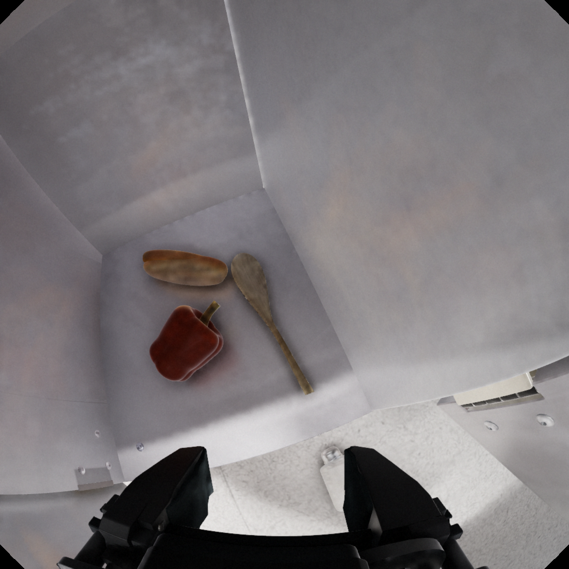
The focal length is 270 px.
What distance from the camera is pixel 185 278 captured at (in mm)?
240

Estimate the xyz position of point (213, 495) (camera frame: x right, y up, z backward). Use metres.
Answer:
(-0.090, -0.266, -0.251)

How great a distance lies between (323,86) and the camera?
0.078m

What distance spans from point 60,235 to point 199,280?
0.562 feet

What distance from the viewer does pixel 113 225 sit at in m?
0.269

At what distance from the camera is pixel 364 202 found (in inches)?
3.59

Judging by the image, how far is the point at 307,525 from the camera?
22.5cm

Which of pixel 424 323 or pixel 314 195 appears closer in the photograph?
pixel 424 323

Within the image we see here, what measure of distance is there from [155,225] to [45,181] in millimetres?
150

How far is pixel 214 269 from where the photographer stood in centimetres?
23.6

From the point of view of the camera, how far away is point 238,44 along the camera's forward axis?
15.1cm

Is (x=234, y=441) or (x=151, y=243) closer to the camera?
(x=234, y=441)

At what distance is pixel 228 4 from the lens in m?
0.119

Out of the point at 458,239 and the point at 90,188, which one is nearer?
the point at 458,239

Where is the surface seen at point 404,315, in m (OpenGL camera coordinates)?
(0.045, -0.011, -0.091)

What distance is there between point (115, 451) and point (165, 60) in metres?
0.352

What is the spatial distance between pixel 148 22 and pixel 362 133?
211 millimetres
